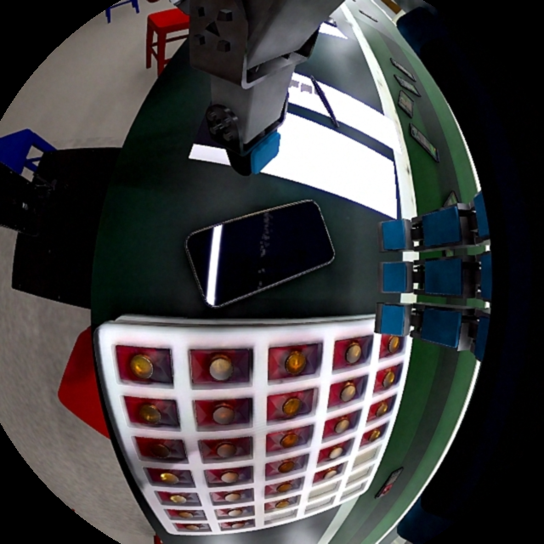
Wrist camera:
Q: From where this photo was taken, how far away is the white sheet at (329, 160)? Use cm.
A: 25.9
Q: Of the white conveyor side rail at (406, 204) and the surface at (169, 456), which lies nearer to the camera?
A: surface at (169, 456)
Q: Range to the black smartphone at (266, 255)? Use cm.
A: 21.8
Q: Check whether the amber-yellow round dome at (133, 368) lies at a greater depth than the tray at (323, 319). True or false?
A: false
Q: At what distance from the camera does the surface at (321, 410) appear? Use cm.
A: 19.3
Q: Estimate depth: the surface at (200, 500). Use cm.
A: 14.3
